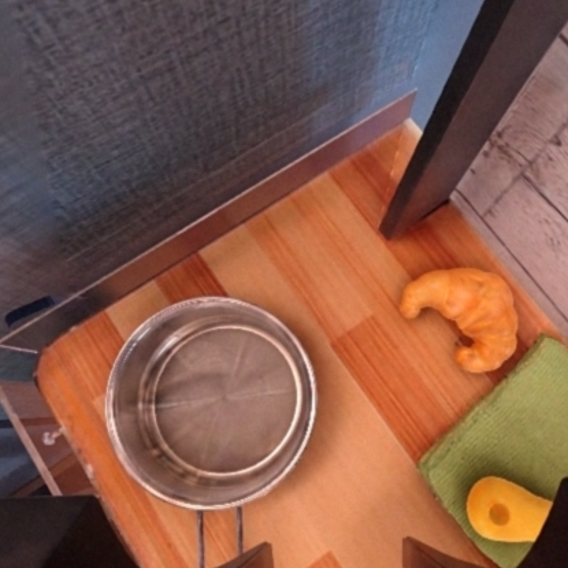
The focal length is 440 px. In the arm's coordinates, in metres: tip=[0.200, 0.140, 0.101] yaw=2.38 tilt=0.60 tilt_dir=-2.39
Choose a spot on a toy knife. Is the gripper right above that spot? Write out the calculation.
Toy knife: at (519, 507)
Where the gripper would land: (330, 497)
Offset right in the picture ≈ 0.087 m
Offset up in the picture ≈ -0.003 m
Picture right, in the arm's axes = (cos(yaw), sin(yaw)) = (cos(2.38), sin(2.38)) = (-0.724, 0.690)
Picture up, in the arm's axes = (-sin(yaw), cos(yaw)) = (-0.690, -0.724)
Move = offset right · picture right + offset up · picture up = 0.087 · (-0.724, 0.690) + (-0.003) · (-0.690, -0.724) = (-0.061, 0.062) m
Goal = tip + move = (0.200, 0.140) + (-0.061, 0.062) = (0.139, 0.202) m
Distance to move = √((-0.061)² + 0.062²) = 0.087 m
Lined up (within 0.02 m)? 0.087 ≥ 0.02, so no
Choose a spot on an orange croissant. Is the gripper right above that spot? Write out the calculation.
Orange croissant: at (476, 314)
Where the gripper would land: (330, 497)
Offset right in the picture ≈ 0.079 m
Offset up in the picture ≈ 0.089 m
Picture right, in the arm's axes = (cos(yaw), sin(yaw)) = (cos(2.38), sin(2.38)) = (-0.724, 0.690)
Picture up, in the arm's axes = (-sin(yaw), cos(yaw)) = (-0.690, -0.724)
Move = offset right · picture right + offset up · picture up = 0.079 · (-0.724, 0.690) + 0.089 · (-0.690, -0.724) = (-0.119, -0.010) m
Goal = tip + move = (0.200, 0.140) + (-0.119, -0.010) = (0.081, 0.130) m
Distance to move = √((-0.119)² + (-0.010)²) = 0.119 m
Lined up (within 0.02 m)? 0.119 ≥ 0.02, so no
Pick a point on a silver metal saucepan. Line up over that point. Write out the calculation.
Silver metal saucepan: at (182, 393)
Where the gripper would land: (330, 497)
Offset right in the picture ≈ -0.076 m
Offset up in the picture ≈ 0.056 m
Picture right, in the arm's axes = (cos(yaw), sin(yaw)) = (cos(2.38), sin(2.38)) = (-0.724, 0.690)
Picture up, in the arm's axes = (-sin(yaw), cos(yaw)) = (-0.690, -0.724)
Move = offset right · picture right + offset up · picture up = -0.076 · (-0.724, 0.690) + 0.056 · (-0.690, -0.724) = (0.016, -0.093) m
Goal = tip + move = (0.200, 0.140) + (0.016, -0.093) = (0.216, 0.047) m
Distance to move = √(0.016² + (-0.093)²) = 0.094 m
Lined up before moving (within 0.02 m)? 0.094 ≥ 0.02, so no
